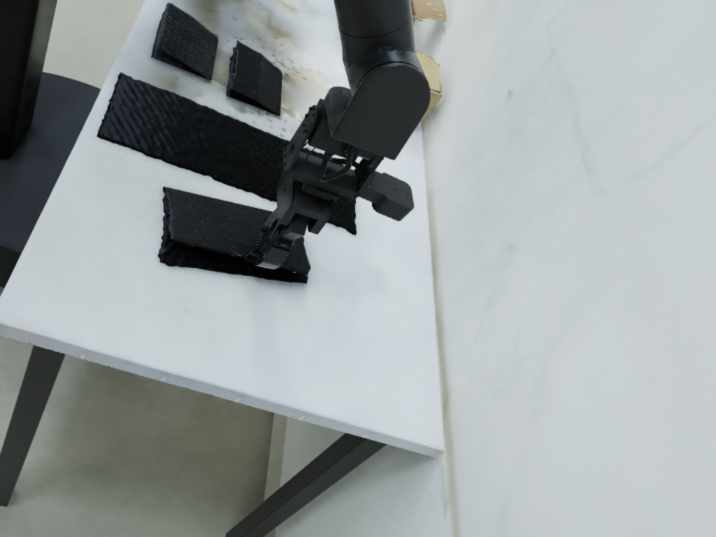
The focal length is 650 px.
depth margin the spot at (x=463, y=46) over the black bubble wrap sheet at pixel (x=193, y=41): 0.22 m.
the spot at (x=528, y=78) observed depth: 1.07 m.
depth reading for the spot at (x=305, y=471): 1.14 m.
camera-to-spot at (x=542, y=327) distance: 0.82 m.
